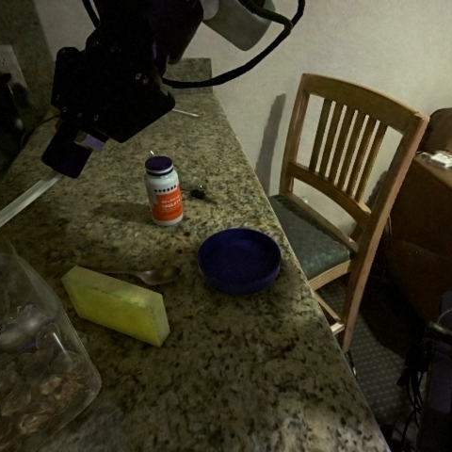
Along its longest axis, how long is the pale yellow block at pixel (121,311)?
a: 1.9 cm b: 3.5 cm c: 6.6 cm d: 12.4 cm
Answer:
d
Between the pale yellow block at pixel (121,311) and the keys at pixel (195,191), what's the distance?
a: 30.4 cm b: 53.6 cm
Answer:
a
How far is the pale yellow block at pixel (121,311) from where the picture was taken?
a: 77.3 cm b: 35.2 cm c: 16.1 cm
Answer:
b
Okay, the keys at pixel (195,191) versus the wooden chair at pixel (318,264): which one's closer to the camera?
a: the wooden chair b: the keys
Answer:
b
